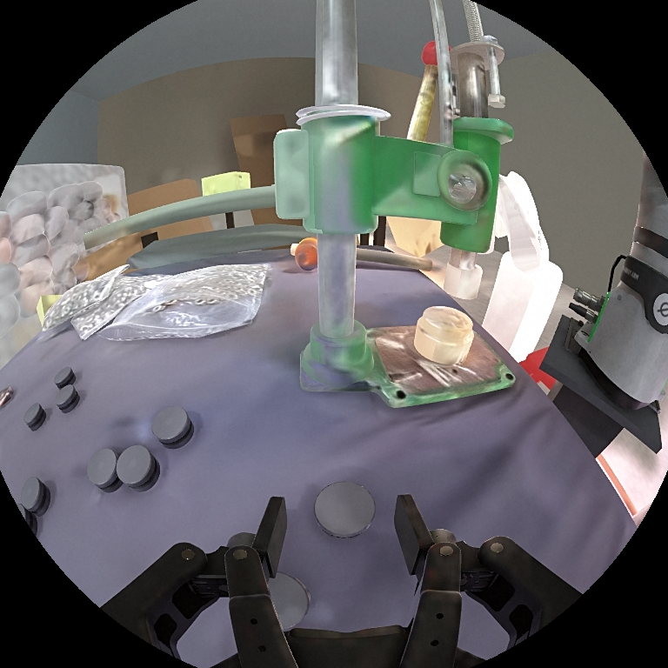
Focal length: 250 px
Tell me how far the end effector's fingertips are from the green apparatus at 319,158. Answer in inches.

7.6 in

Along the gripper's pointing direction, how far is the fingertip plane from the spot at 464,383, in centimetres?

9.2 cm

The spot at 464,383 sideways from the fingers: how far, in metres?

0.111 m right

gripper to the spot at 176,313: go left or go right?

Left

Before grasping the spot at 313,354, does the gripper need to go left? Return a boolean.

True

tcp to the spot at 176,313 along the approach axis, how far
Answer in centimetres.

19.5 cm

